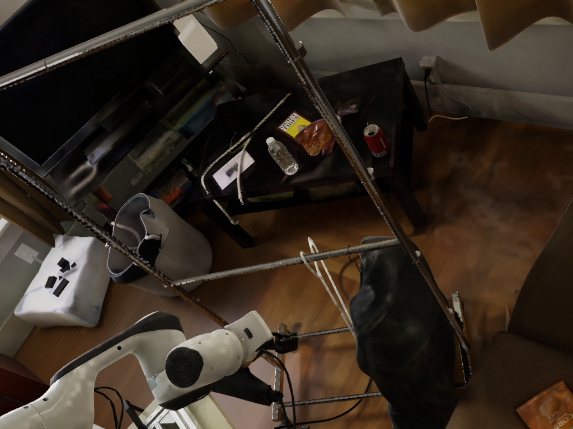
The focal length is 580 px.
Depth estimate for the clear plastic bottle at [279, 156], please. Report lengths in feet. 7
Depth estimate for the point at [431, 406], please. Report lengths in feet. 5
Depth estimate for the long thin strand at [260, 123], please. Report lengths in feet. 8
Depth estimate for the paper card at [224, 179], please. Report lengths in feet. 8
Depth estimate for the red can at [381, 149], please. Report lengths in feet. 7
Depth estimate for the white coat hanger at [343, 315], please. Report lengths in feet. 5
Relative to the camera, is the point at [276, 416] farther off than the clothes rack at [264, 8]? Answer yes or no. yes
